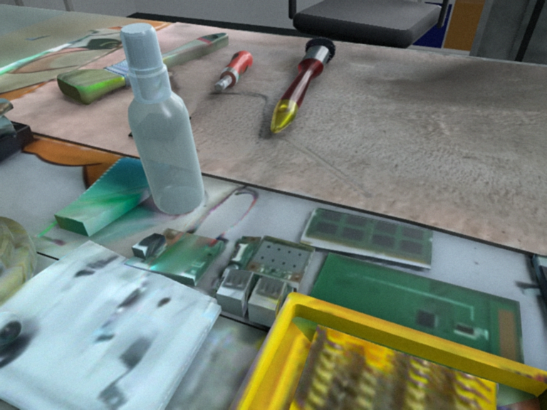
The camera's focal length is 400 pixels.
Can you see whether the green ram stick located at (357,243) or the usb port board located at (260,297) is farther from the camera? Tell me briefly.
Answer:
Probably the green ram stick.
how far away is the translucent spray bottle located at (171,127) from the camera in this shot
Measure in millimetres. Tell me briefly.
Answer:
It's 206 millimetres away.
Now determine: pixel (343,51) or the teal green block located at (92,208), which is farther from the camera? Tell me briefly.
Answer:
Farther: pixel (343,51)
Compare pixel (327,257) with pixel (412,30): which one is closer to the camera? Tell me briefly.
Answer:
Should be pixel (327,257).
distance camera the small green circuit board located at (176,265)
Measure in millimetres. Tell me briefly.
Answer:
Its depth is about 207 millimetres.
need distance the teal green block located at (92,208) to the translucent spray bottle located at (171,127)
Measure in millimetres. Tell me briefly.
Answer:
My estimate is 77 millimetres.
